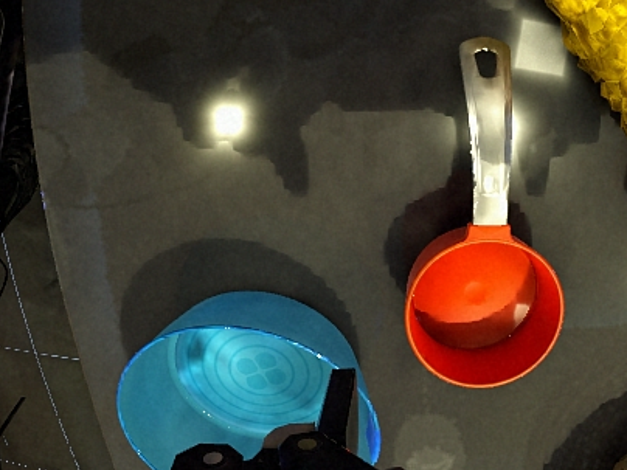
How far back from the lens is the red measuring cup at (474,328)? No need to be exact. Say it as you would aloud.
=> Twenty-four centimetres.
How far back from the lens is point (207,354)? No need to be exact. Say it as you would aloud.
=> Twenty-eight centimetres.
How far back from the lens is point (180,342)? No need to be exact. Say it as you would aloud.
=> Twenty-seven centimetres.
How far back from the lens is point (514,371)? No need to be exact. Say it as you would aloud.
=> Twenty-one centimetres.
